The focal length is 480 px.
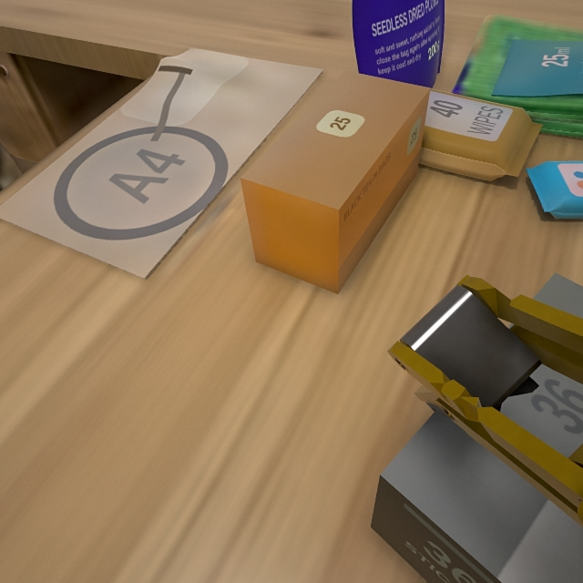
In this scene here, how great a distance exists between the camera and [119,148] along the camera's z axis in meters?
0.470

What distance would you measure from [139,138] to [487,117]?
325 millimetres

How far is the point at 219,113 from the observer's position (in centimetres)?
49.8

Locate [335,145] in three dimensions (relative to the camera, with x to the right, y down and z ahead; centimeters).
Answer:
(2.9, -9.7, 31.8)

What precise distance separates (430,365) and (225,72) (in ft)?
1.703

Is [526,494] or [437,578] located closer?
[526,494]

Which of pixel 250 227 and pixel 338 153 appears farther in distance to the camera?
pixel 250 227

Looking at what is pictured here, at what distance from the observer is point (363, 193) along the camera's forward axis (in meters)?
0.305

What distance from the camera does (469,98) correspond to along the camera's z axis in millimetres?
428

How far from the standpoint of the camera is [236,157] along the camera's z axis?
44.6cm

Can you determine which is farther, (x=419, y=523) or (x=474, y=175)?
(x=474, y=175)

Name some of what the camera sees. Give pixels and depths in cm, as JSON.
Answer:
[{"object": "long orange box", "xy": [309, 176], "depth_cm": 29.9}, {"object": "gold pack", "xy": [485, 152], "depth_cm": 38.3}, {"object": "flat rectangular sheet", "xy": [162, 184], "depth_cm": 42.8}, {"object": "teal flat sachet", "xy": [555, 63], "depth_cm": 45.2}]

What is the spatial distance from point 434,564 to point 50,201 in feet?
1.319

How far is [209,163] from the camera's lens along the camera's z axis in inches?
17.43

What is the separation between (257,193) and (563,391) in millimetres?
200

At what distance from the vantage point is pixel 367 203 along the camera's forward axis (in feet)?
1.054

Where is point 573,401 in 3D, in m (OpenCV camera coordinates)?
(0.111, 0.043, 0.189)

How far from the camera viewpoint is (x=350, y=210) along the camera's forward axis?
0.296 metres
